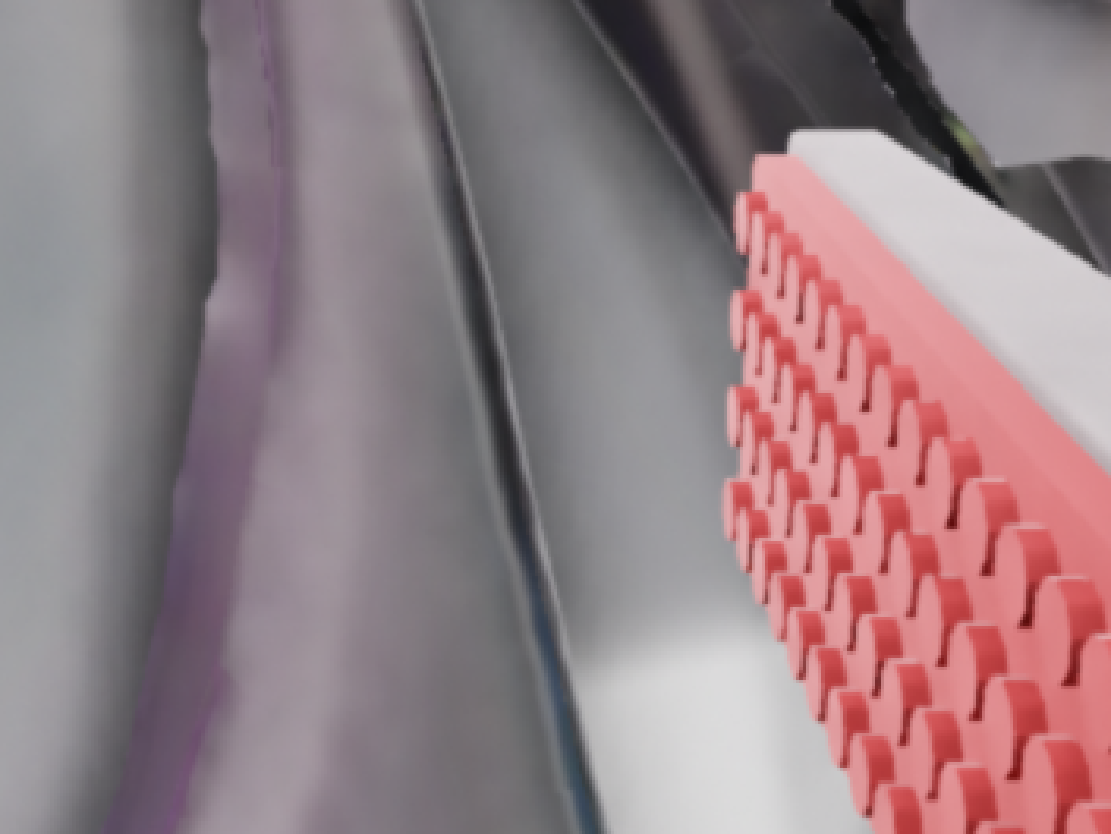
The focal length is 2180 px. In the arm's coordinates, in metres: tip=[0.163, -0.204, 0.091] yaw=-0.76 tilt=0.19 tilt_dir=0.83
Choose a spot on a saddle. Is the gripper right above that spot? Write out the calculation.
Saddle: pixel (335, 420)
Spot straight below the gripper: (306, 239)
Offset right in the image ~ 0.002 m
Offset up in the image ~ -0.016 m
Image right, in the arm's axes = (cos(yaw), sin(yaw)) = (cos(-0.76), sin(-0.76)) = (0.725, -0.689)
Image up, in the arm's axes = (-sin(yaw), cos(yaw)) = (0.689, 0.725)
Move = offset right * image right + offset up * image up = 0.002 * (0.725, -0.689) + (-0.016) * (0.689, 0.725) = (-0.010, -0.013) m
Target = tip + move = (0.163, -0.204) + (-0.010, -0.013) = (0.153, -0.217) m
Length of the move = sqrt((-0.010)**2 + (-0.013)**2) = 0.016 m
Lined up (within 0.02 m)? 0.016 < 0.02, so yes
